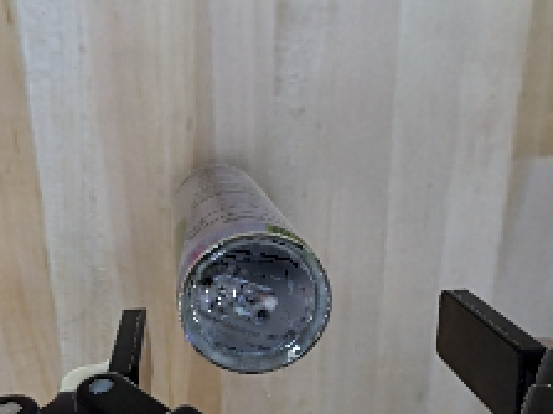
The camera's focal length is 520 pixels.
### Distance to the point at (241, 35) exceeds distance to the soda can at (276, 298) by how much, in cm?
Looks like 10.6 cm.

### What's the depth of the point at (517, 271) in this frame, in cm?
Approximately 35.3 cm.

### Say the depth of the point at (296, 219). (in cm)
Somewhere near 31.5 cm.

